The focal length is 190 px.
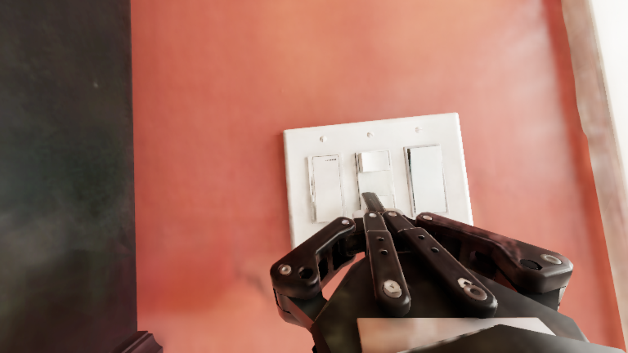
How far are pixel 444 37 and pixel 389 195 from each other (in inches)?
6.69

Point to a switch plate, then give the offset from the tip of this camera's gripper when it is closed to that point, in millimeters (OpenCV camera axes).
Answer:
(383, 136), offset (20, -60, 16)

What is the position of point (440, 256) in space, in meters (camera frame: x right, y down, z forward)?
(0.052, 0.033, 0.079)

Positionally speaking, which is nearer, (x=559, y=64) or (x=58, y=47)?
(x=58, y=47)

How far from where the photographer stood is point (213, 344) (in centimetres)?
18.9

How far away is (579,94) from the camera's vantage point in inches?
7.13

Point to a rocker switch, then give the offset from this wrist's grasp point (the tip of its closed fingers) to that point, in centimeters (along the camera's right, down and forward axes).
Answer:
(426, 158), offset (5.5, -3.8, 0.7)

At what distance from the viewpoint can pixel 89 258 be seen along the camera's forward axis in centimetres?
13.1

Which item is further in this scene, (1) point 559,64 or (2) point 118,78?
(1) point 559,64

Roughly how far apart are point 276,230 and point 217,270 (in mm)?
72

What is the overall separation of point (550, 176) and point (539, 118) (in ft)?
0.18

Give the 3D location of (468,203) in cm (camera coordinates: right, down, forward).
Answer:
(14.1, 2.5, 17.6)

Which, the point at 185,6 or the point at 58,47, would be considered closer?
the point at 58,47

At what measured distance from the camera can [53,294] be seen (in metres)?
0.11

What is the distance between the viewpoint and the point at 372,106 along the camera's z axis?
0.20m

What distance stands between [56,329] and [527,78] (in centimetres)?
40.9

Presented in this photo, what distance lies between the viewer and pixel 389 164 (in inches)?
7.17

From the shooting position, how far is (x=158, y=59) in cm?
21.4

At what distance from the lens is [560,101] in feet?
0.60
